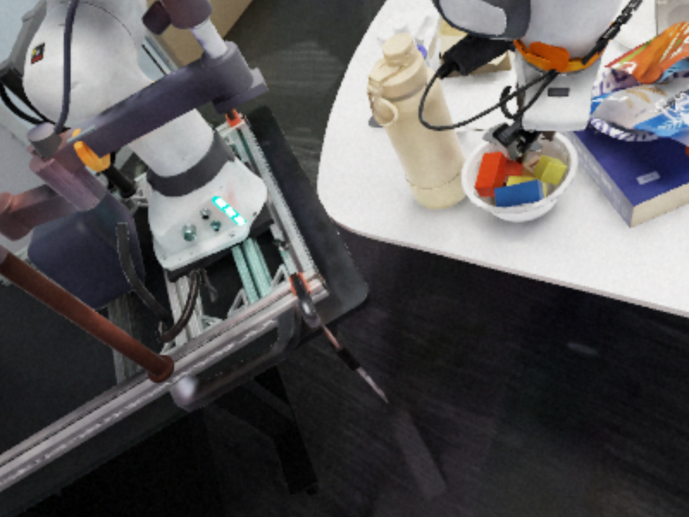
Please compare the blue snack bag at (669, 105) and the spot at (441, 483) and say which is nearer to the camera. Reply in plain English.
The blue snack bag at (669, 105), it seems.

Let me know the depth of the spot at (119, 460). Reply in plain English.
Its depth is about 1558 millimetres.

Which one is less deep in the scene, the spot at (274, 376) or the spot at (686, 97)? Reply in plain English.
Looks like the spot at (686, 97).

